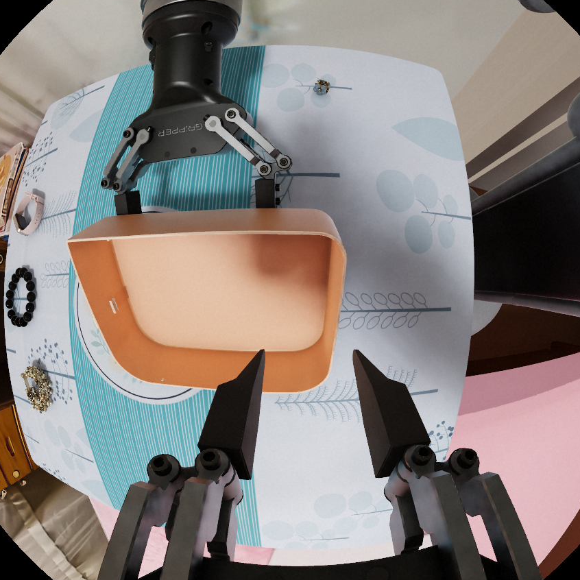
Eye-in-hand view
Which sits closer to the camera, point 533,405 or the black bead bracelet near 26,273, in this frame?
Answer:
black bead bracelet near 26,273
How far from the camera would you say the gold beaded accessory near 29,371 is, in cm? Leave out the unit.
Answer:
23
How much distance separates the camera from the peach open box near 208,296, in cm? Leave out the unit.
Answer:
20
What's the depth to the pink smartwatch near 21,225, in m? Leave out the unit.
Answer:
0.23
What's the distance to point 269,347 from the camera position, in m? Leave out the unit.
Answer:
0.23
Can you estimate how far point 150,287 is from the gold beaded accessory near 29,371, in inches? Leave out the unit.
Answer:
11
